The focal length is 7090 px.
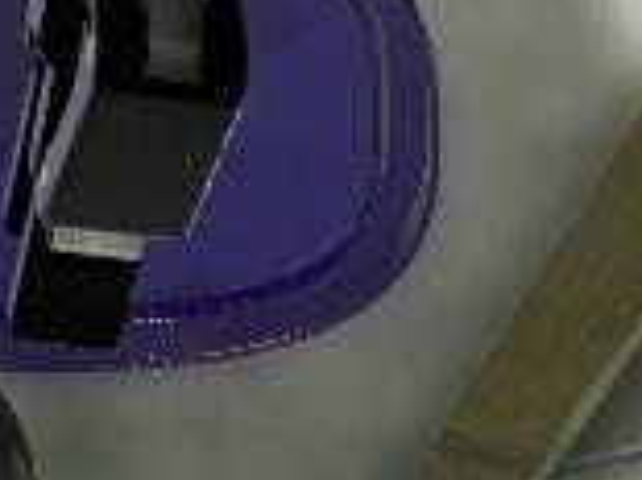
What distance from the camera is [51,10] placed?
4.187 feet

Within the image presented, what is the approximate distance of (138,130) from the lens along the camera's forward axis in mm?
1244

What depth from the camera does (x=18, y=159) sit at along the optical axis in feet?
4.394

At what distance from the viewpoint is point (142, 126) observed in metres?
1.243

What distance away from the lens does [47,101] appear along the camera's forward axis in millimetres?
1287

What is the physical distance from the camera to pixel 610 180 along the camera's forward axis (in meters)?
1.382

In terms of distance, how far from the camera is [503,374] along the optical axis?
1.329 metres

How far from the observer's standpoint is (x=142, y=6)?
4.094ft

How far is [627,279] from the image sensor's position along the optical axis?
1355 millimetres
